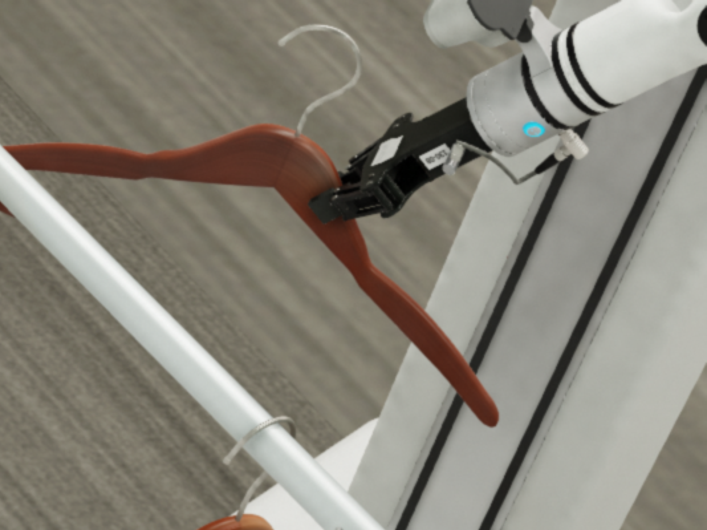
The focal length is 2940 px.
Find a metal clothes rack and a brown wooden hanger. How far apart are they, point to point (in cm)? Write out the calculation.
Metal clothes rack: at (105, 287), depth ≈ 184.4 cm
Brown wooden hanger: at (295, 156), depth ≈ 194.2 cm
Gap in the image plane ≈ 14.7 cm
Depth gap = 194.2 - 184.4 = 9.8 cm
Total distance = √(gap in the image plane² + depth gap²) = √(14.7² + 9.8²) = 17.7 cm
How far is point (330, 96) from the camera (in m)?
1.918
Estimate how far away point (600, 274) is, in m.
2.521
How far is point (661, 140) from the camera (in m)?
2.425
